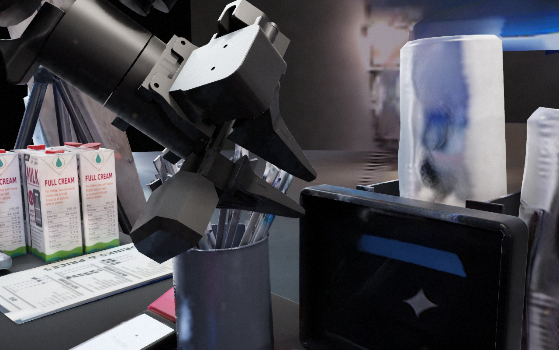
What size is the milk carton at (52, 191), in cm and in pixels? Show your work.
True size ≈ 19.4 cm
Opposite edges: (50, 154), (58, 260)
Size in the image = √((58 − 50)² + (260 − 154)²) = 106 px
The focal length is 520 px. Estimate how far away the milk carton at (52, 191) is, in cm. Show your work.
Distance from the camera = focal length × true size ÷ size in the image = 520 × 19.4 ÷ 106 = 95.2 cm
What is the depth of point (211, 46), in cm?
32.3
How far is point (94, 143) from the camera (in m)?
1.02
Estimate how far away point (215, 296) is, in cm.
49.2
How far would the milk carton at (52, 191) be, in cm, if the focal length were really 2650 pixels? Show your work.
Distance from the camera = focal length × true size ÷ size in the image = 2650 × 19.4 ÷ 106 = 485.0 cm
